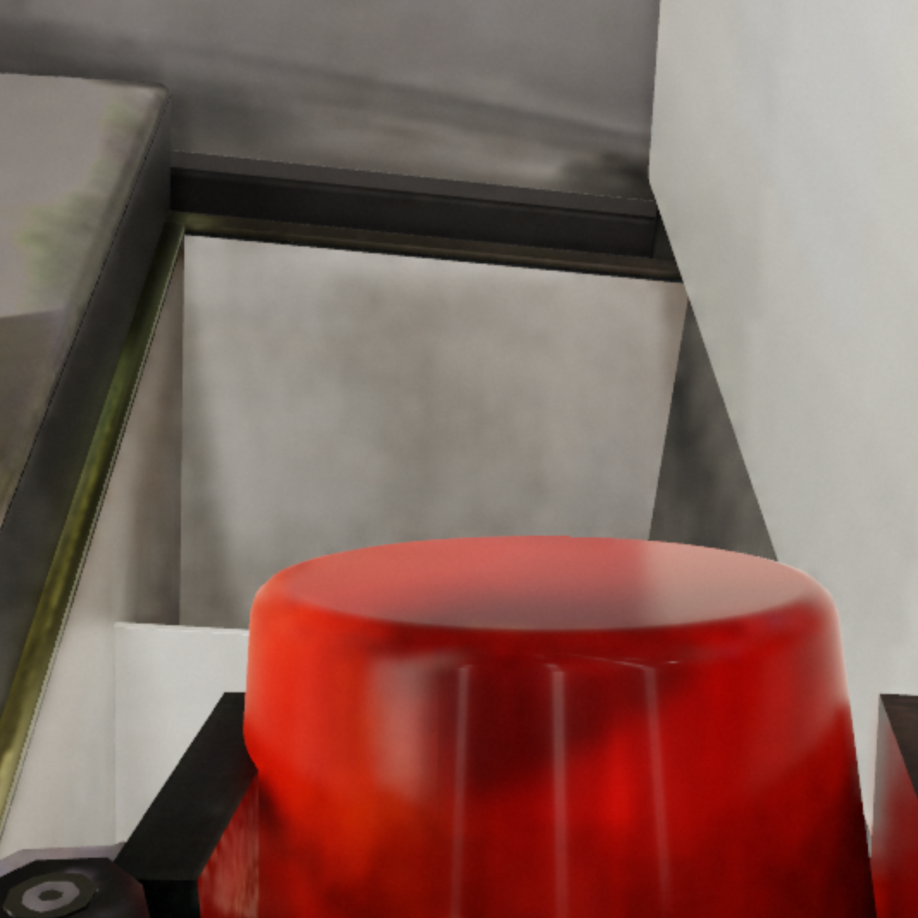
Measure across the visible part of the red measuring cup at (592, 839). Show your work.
True size ≈ 5.0 cm
Edge pixels: (258, 847), (866, 834)
Apparent size = sqrt((866 - 258)^2 + (847 - 834)^2) = 608 px
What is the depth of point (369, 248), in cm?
126.5
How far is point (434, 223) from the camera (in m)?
1.301
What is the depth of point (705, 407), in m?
1.217
